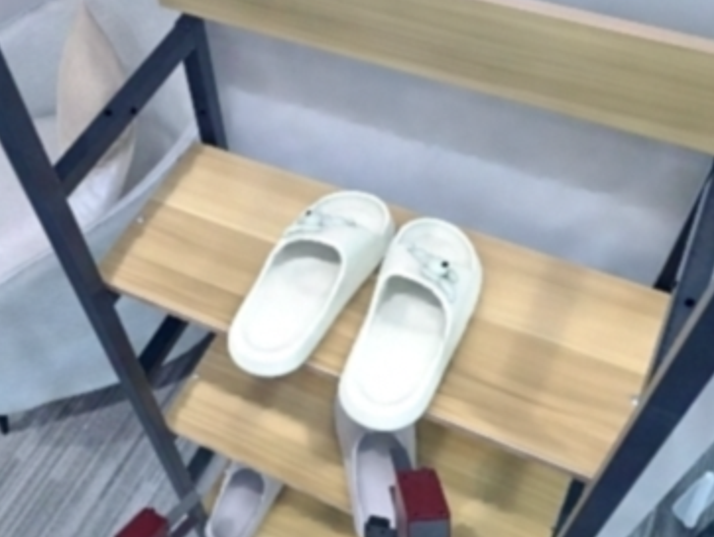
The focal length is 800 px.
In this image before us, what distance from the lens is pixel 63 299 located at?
1502 mm

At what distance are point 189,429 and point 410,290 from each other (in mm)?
494

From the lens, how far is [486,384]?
81.3 centimetres

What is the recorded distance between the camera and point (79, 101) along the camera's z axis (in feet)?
5.253

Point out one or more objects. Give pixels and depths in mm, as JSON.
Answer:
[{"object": "grey slipper", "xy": [233, 518], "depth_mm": 1453}, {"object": "shoe rack", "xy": [537, 421], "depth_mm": 789}, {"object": "translucent whitish slab", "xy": [695, 504], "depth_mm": 1735}, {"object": "white slipper", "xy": [315, 258], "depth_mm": 878}]

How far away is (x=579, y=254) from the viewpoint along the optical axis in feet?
3.175

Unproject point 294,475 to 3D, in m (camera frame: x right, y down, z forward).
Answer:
(-0.091, 0.297, 1.133)

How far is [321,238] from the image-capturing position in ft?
2.702

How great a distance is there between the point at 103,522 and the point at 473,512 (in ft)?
3.362

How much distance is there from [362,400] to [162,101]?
133.7 cm

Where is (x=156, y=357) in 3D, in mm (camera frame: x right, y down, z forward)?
(-272, 120, 1057)

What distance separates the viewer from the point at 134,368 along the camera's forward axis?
1005 mm

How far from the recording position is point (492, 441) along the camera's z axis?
0.782 metres

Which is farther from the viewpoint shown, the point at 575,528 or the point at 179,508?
the point at 179,508

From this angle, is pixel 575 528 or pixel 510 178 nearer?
pixel 575 528

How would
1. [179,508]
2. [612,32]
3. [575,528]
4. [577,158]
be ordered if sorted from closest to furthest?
[612,32] → [575,528] → [577,158] → [179,508]

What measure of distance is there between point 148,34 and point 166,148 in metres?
0.255

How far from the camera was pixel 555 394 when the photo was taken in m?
0.807
